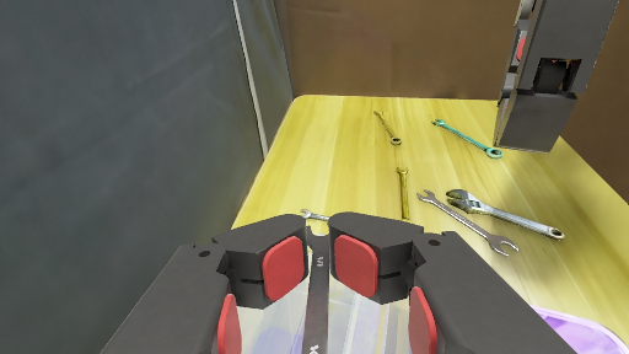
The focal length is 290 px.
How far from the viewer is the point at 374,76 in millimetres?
778

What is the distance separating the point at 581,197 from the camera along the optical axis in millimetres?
457

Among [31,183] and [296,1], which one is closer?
[31,183]

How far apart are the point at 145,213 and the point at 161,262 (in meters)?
0.06

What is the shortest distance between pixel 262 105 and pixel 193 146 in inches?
10.18

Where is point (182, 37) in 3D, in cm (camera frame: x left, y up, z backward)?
(14.0, 14.8, -30.6)

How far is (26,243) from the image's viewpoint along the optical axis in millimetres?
170

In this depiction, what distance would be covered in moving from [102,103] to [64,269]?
0.12m

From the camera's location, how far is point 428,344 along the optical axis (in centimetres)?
10.9

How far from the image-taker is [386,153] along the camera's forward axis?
1.897 ft

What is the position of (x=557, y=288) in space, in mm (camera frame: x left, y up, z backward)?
(-287, -132, -341)

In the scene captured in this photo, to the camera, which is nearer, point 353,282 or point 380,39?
point 353,282

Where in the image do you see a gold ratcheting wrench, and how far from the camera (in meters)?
(403, 198), 0.464 meters

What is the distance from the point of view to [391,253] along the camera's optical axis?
0.506 ft

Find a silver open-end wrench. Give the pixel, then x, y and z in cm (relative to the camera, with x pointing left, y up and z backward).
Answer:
[494,241], at (-24.4, -8.8, -39.1)

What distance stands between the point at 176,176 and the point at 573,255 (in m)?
0.50

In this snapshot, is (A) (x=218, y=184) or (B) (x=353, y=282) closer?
(B) (x=353, y=282)

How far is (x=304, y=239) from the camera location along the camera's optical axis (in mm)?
180

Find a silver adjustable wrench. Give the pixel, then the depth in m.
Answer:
(473,207), 0.437 m

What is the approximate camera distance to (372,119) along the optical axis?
2.266ft

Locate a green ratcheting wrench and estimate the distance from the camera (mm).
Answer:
(489,154), 546 mm
